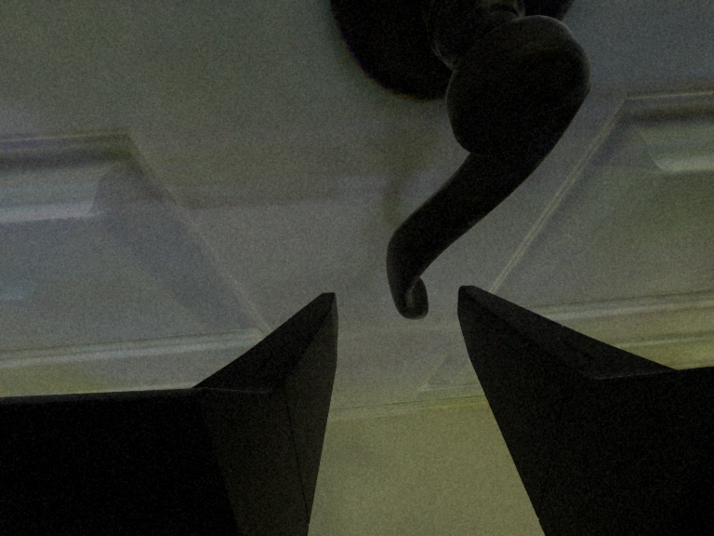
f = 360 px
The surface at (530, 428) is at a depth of 7 cm.
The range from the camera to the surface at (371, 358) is 42 cm.
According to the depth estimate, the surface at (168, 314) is 26 cm from the camera.
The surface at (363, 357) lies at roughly 41 cm from the camera.
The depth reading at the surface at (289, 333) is 8 cm.
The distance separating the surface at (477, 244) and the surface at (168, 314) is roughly 22 cm.
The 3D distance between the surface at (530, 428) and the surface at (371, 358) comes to 36 cm.
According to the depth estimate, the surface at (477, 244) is 21 cm from the camera.
